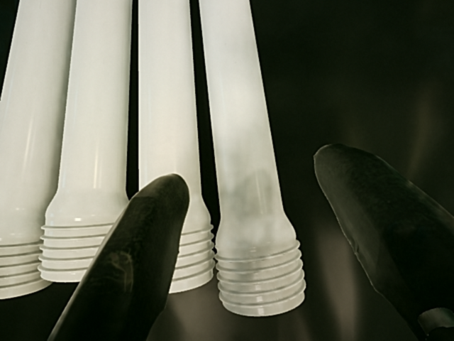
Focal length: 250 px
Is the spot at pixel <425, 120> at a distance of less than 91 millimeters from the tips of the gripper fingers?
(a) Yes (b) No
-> (b) No
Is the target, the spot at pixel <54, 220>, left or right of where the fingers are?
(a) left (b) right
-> (a) left
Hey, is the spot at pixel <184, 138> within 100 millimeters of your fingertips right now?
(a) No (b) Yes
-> (b) Yes
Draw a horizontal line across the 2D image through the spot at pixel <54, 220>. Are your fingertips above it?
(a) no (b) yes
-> (b) yes
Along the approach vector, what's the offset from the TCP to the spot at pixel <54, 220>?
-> 10 millimeters
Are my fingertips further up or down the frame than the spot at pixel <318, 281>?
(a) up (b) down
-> (a) up
